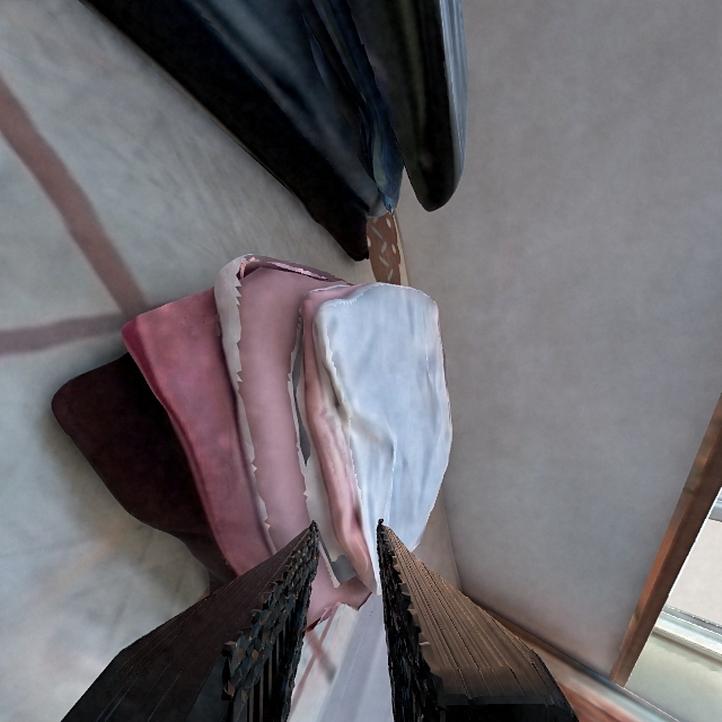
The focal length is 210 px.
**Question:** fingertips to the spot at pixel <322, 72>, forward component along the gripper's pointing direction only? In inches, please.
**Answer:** 0.5 in more.

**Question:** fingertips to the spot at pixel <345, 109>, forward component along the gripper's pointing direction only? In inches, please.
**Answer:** 0.9 in more.

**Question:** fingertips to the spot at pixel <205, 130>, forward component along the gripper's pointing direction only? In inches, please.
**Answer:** 1.1 in more.

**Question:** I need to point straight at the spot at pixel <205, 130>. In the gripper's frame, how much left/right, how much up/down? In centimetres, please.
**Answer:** Aligning the claw with the spot at pixel <205, 130> in the gripper frame takes 9.7 cm left and 24.1 cm up.

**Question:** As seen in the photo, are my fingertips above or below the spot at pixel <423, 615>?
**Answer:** In the photo, the fingertips are above the spot at pixel <423, 615>.

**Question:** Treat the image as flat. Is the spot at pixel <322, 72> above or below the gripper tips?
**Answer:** The spot at pixel <322, 72> appears above the gripper tips in the image.

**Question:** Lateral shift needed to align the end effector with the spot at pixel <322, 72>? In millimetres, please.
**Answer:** My estimate is 17 mm left.

